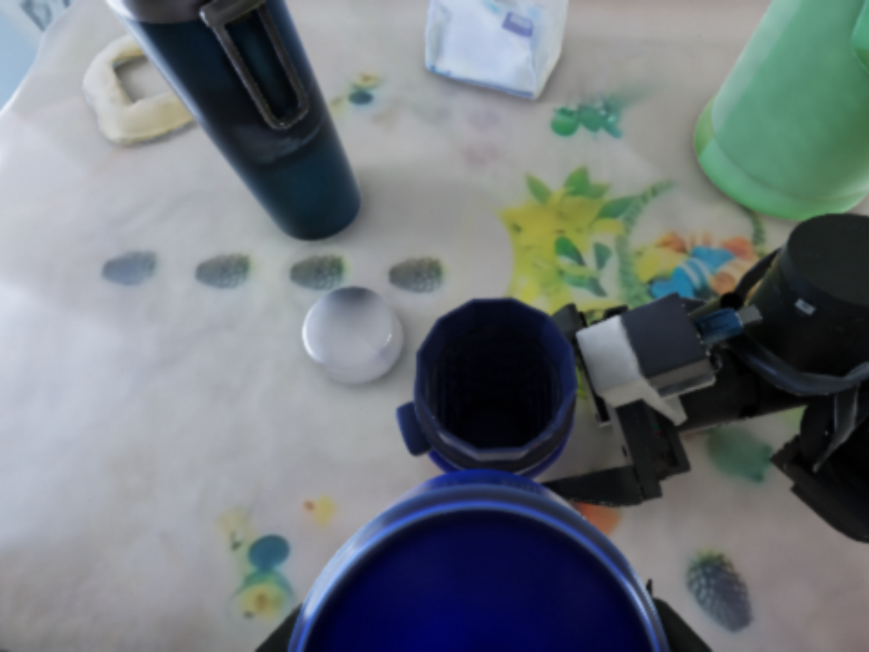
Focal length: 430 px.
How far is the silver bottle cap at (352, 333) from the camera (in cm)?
32.6
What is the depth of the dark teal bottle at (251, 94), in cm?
28.0
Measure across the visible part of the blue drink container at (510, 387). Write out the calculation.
Actual size ≈ 5.6 cm
Endpoints: (414, 381), (575, 392)
Apparent size = sqrt((575 - 414)^2 + (392 - 381)^2) = 161 px
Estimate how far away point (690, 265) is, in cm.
37.4
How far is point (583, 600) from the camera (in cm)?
6.9
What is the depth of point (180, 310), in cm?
35.8
